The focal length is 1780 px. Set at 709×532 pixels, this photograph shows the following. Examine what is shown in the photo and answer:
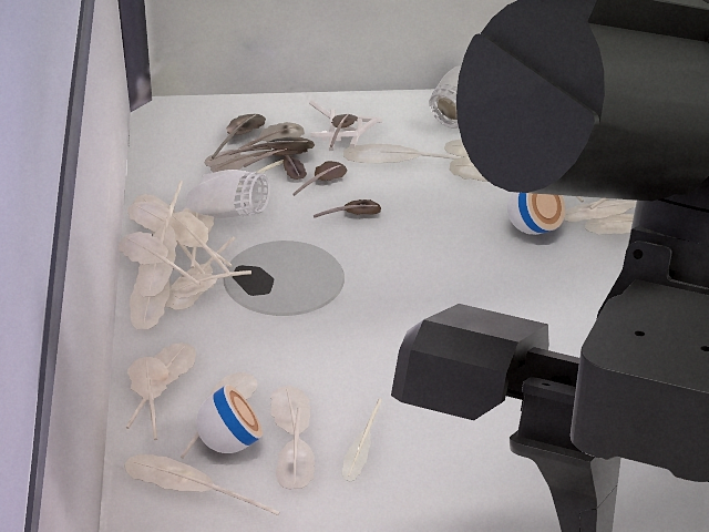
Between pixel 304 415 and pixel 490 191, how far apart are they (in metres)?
0.195

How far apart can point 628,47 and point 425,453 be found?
297 millimetres

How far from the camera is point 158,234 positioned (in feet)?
2.806

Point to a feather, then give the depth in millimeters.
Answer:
(358, 454), 752 millimeters

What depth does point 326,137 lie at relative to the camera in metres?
0.924

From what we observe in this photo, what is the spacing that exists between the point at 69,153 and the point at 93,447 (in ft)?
0.390

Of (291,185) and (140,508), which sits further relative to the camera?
(291,185)

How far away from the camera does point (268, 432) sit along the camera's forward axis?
2.518 feet

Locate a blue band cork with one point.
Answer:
(235, 431)

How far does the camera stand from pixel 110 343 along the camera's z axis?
31.40 inches

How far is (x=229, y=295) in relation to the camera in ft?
2.754

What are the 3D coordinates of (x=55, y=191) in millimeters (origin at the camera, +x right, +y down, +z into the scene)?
(-109, -27, 653)

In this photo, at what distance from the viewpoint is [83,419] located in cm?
68.4

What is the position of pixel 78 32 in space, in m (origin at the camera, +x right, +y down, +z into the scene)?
(-0.117, -0.099, 0.756)

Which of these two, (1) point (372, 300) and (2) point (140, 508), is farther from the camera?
(1) point (372, 300)

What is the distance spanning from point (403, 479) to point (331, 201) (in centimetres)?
19.8

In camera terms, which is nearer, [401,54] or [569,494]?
[569,494]

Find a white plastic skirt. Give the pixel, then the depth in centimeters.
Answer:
(217, 202), 87.9 centimeters

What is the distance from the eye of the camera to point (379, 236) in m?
0.878

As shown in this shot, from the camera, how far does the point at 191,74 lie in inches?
38.08
